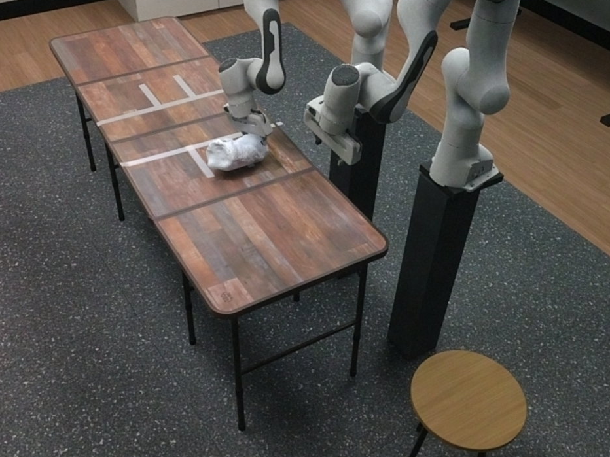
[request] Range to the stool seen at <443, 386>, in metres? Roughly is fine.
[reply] 2.0
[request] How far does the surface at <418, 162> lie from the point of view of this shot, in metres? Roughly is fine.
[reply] 3.5
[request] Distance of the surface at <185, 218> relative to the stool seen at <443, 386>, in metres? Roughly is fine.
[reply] 0.9
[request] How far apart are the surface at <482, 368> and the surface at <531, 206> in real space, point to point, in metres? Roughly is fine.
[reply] 1.5
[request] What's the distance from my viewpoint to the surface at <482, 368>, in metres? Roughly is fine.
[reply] 2.0
